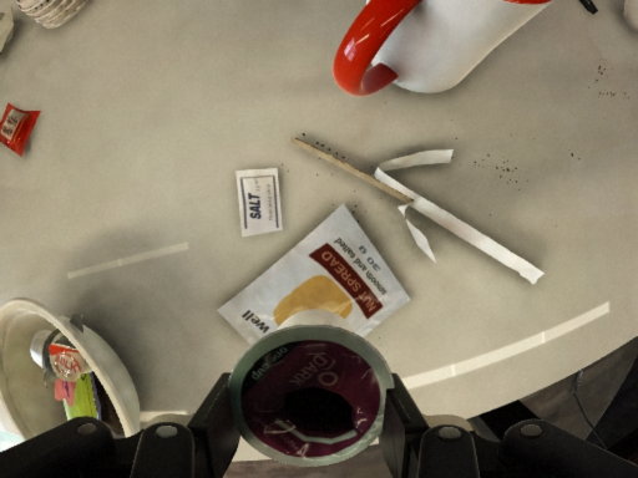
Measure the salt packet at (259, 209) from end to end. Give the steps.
Physical size ≈ 3.9 cm
Endpoints: (256, 169), (262, 233)
Size in the image = √((262 − 256)² + (233 − 169)²) = 64 px
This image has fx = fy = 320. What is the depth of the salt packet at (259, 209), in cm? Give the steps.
Distance = focal length × physical size / size in the image = 320 × 3.9 / 64 = 19.5 cm
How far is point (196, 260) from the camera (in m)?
0.193
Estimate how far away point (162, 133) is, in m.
0.193
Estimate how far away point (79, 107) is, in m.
0.196
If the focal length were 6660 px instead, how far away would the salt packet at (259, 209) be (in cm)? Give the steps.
Distance = focal length × physical size / size in the image = 6660 × 3.9 / 64 = 405.8 cm
